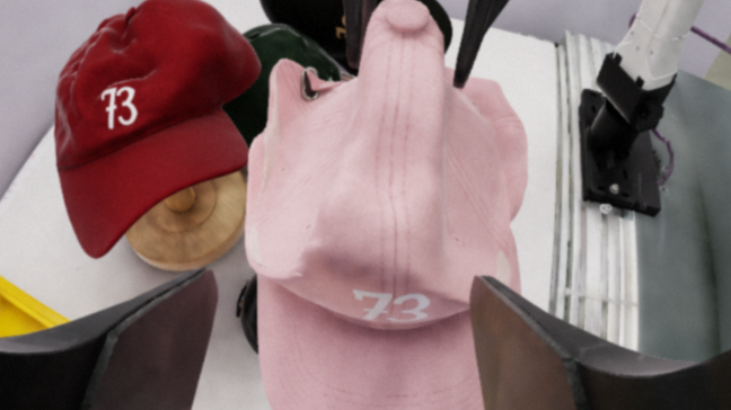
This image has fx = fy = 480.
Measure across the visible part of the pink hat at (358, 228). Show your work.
Real size ≈ 12.6 cm
Endpoints: (244, 223), (513, 236)
Apparent size = √((513 − 244)² + (236 − 223)²) = 269 px
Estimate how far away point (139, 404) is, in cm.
9.6
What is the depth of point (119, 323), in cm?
9.1
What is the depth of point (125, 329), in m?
0.09
